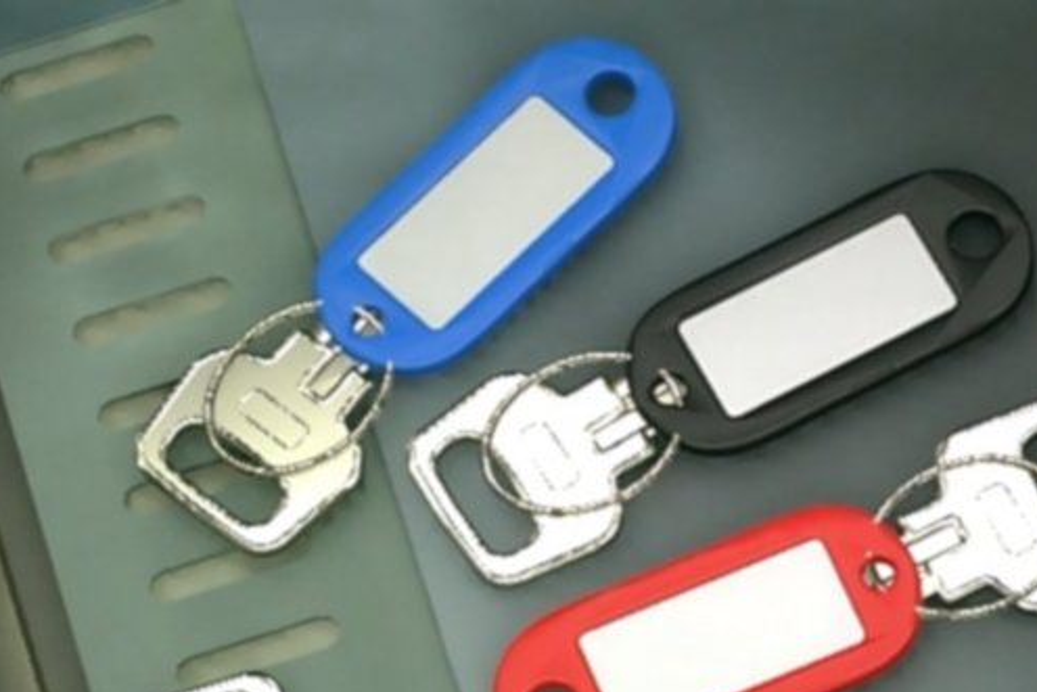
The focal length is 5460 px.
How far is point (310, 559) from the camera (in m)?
0.613
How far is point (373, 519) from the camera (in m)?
0.614
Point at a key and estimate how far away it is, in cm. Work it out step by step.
Position in the image: (791, 358)
Edge pixels: (437, 519), (1028, 223)
Apparent size = sqrt((1028 - 437)^2 + (519 - 223)^2) = 661 px
True size ≈ 7.5 cm
Depth = focal length * true size / apparent size = 5460 * 7.5 / 661 = 62.0 cm
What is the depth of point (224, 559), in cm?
61.5
